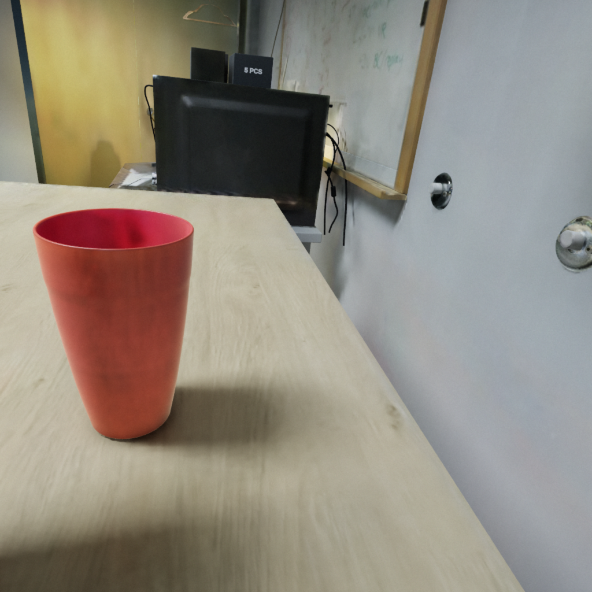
Kindly provide the distance between the spot at pixel <54, 299> and the red cup seen at <110, 350>. Answer in metres. Round it.
0.04m
What distance is the red cup seen at <110, 350> from the camera at (metres)? Round it.
0.22m
Work out whether the spot at pixel <54, 299> or the spot at pixel <178, 363> is the more distant one.
the spot at pixel <178, 363>
Is the spot at pixel <156, 466> more remote from the camera than the spot at pixel <48, 356>?
no
How far off is the spot at pixel <156, 466> from the spot at pixel <278, 276> (metres)? Round it.
0.33m
Need depth of the spot at pixel <558, 256> from the camera. Answer in metres. Round it.
0.61m
Quick one: depth of the spot at pixel <325, 481> (metres)? Round it.
0.25m
